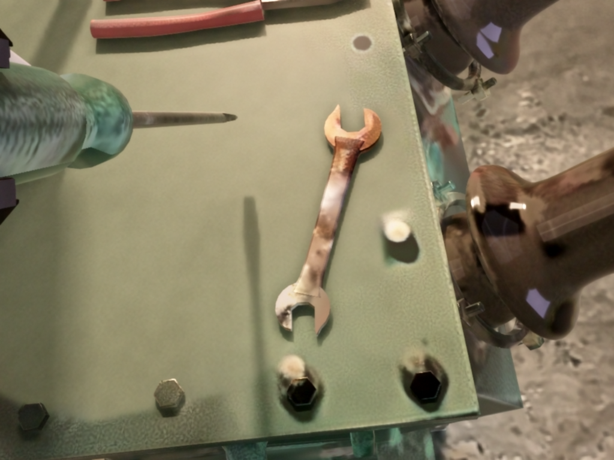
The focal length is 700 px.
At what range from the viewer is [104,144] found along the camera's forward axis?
8.70 inches

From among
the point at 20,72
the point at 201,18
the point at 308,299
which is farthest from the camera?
the point at 201,18

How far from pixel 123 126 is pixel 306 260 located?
0.849 feet

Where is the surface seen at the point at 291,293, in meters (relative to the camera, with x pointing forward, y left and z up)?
(0.461, 0.010, -0.042)

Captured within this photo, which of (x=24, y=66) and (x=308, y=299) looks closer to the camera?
(x=24, y=66)

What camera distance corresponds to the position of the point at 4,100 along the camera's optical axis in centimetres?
14.9

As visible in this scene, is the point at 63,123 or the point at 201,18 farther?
the point at 201,18

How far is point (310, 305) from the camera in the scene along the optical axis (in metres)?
0.46

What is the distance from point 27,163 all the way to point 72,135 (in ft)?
0.07

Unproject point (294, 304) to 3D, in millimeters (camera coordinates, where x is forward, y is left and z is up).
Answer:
(457, 8, -49)

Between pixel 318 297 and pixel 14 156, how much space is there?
31.6 cm

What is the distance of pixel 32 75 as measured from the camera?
0.17 m

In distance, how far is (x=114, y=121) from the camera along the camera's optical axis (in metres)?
0.22

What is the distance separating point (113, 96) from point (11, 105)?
2.85 inches

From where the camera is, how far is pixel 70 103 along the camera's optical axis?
185 mm

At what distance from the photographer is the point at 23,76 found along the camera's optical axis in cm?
16.6

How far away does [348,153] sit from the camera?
50.8 centimetres
